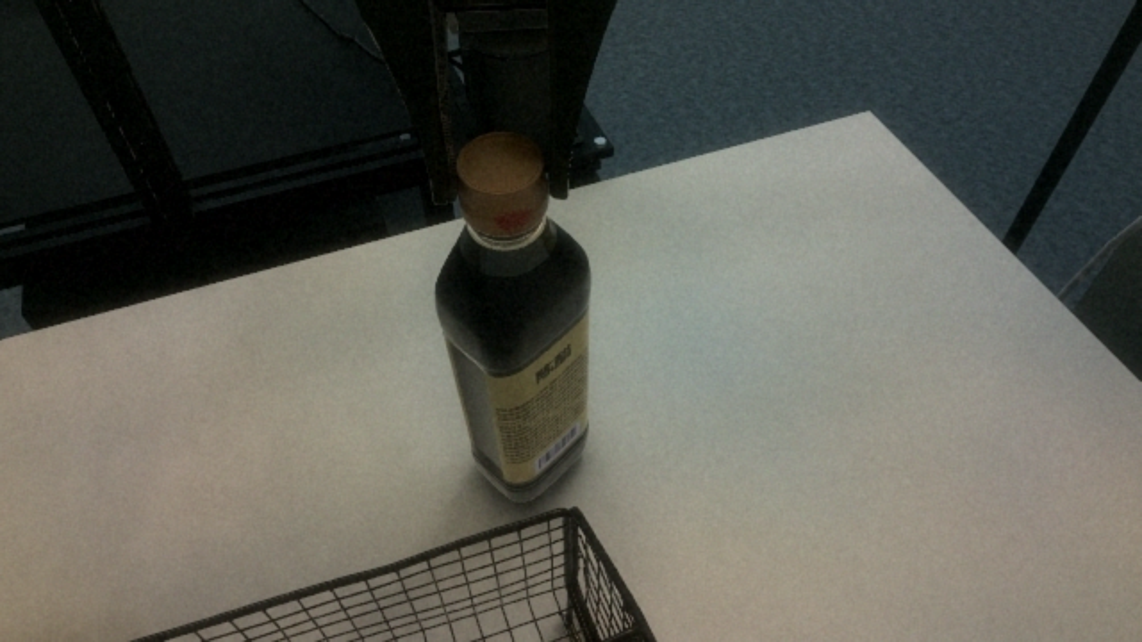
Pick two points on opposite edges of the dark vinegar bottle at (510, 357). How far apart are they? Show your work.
Actual size: about 6.8 cm
Edge pixels: (449, 357), (588, 357)
Size in the image = 588 - 449 = 139 px
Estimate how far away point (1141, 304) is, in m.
0.708
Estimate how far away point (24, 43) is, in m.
0.810
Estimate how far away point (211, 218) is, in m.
0.674
